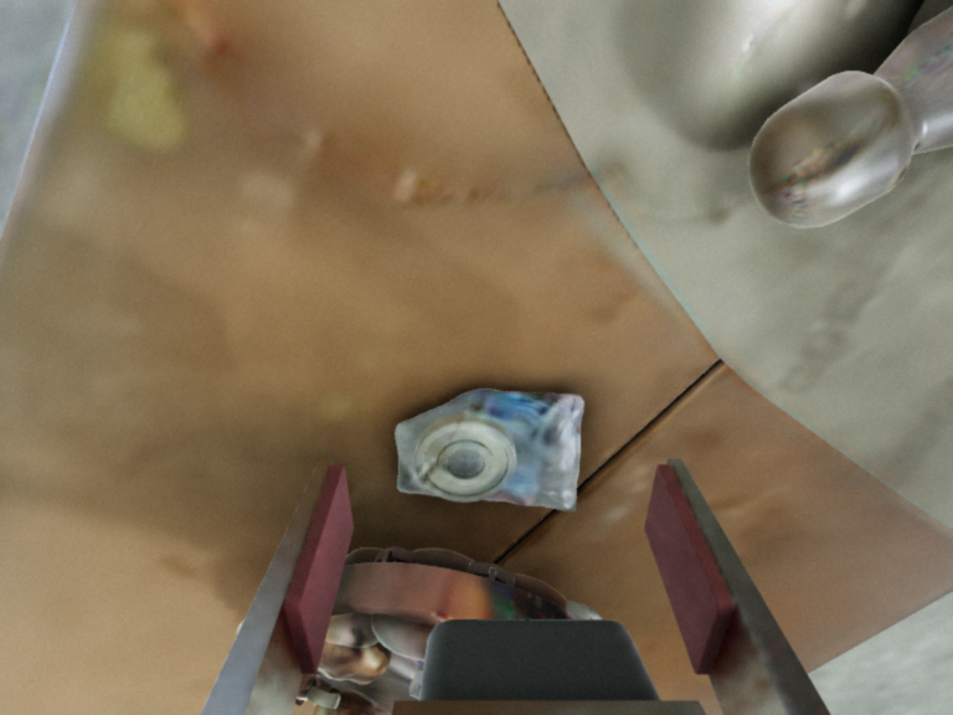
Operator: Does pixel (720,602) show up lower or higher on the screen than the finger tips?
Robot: Pixel (720,602) is lower in the image.
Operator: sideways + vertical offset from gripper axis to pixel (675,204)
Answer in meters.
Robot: It's 0.046m to the right and 0.068m up.
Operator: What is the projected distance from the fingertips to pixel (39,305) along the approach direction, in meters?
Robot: Approx. 0.037m.
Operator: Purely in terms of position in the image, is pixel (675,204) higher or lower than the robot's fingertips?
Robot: Pixel (675,204) is higher in the image.
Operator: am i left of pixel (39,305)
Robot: no
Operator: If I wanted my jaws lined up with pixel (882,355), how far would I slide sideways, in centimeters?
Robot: Close to 11.8cm to the right.
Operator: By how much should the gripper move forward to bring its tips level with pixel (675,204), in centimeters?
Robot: Approx. 3.7cm.
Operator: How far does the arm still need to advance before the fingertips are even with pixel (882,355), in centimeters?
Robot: Around 3.7cm to go.
